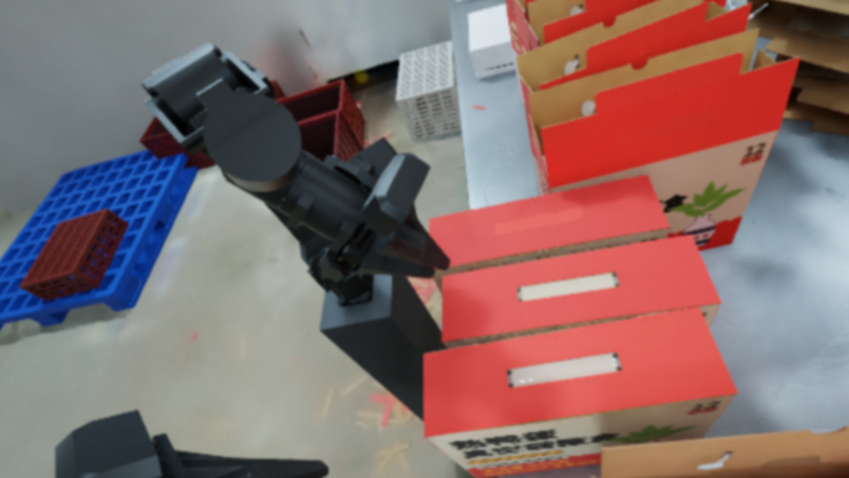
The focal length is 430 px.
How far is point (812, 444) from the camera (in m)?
0.29
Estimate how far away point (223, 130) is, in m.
0.27
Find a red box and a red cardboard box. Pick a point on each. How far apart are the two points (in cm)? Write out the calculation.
Red box: at (479, 319), depth ≈ 45.8 cm
Red cardboard box: at (659, 382), depth ≈ 37.7 cm
Difference in the image plane ≈ 16.4 cm
Depth difference = 45.8 - 37.7 = 8.1 cm
Total distance = sqrt(difference in the image plane^2 + depth difference^2) = sqrt(16.4^2 + 8.1^2) = 18.3 cm
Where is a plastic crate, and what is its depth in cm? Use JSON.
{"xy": [450, 83], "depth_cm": 215.0}
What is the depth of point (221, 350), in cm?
183.1
